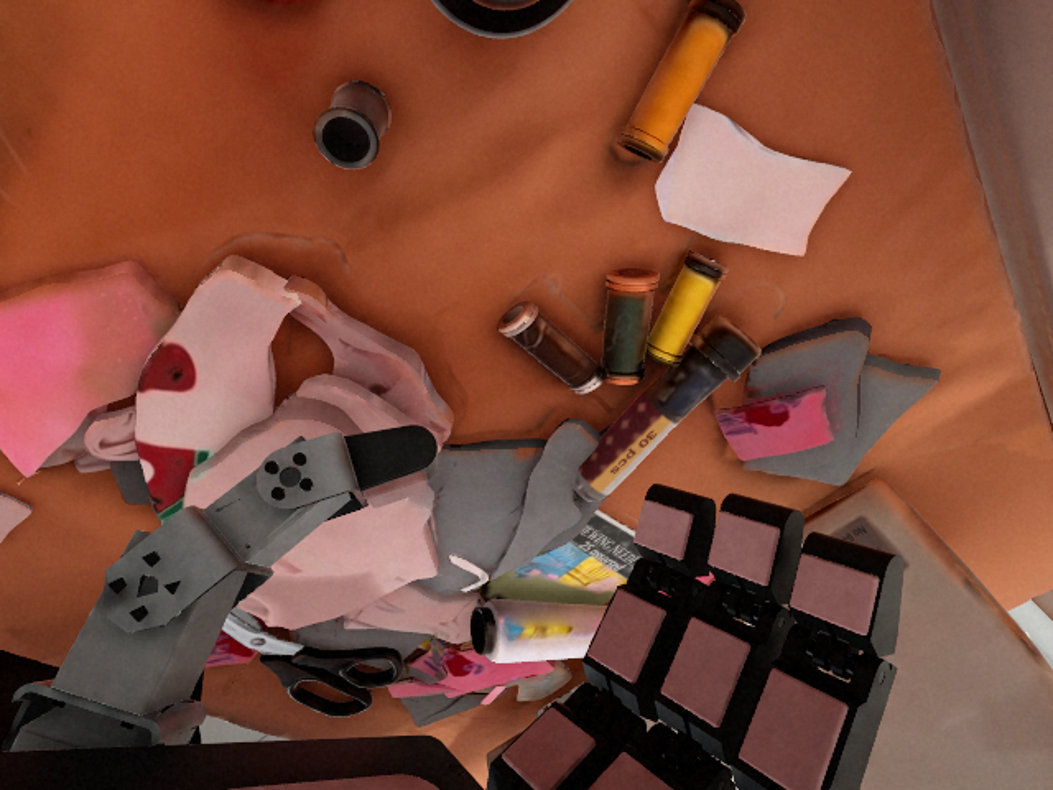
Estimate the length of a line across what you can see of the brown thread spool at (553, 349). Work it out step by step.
Real span ≈ 6.0 cm
Opposite edges: (508, 310), (596, 388)
Apparent span = √((596 − 508)² + (388 − 310)²) = 118 px
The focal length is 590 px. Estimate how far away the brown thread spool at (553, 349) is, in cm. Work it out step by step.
Distance from the camera = focal length × real span ÷ apparent span = 590 × 6.0 ÷ 118 = 30.0 cm
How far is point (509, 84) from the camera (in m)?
0.230
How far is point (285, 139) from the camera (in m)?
0.228
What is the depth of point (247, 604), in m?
0.359
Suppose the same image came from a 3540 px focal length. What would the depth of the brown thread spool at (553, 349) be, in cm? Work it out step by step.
Distance from the camera = focal length × real span ÷ apparent span = 3540 × 6.0 ÷ 118 = 180.0 cm
